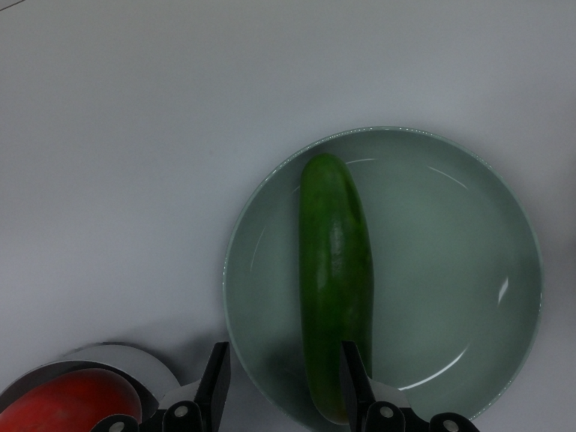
please estimate depth for the green cucumber at pixel [344, 286] -> around 17.4 centimetres
Would you say the surface at [151, 237] sits under 40 centimetres away from the camera? -> yep
Depth to the surface at [92, 315], please. -> around 22.6 centimetres
In three-dimensional space, how far apart are the green cucumber at pixel [344, 286] and the surface at [151, 255]? -> around 13.9 centimetres
What's the distance from my viewpoint to the surface at [35, 242]? -> around 22.5 centimetres
What's the z-distance of the surface at [452, 46] from the camera? -> around 21.5 centimetres
Give me the range from the camera to the surface at [208, 58]. -> around 21.9 centimetres
how far away is the surface at [151, 255] from the camera in this shot -> around 22.4 centimetres
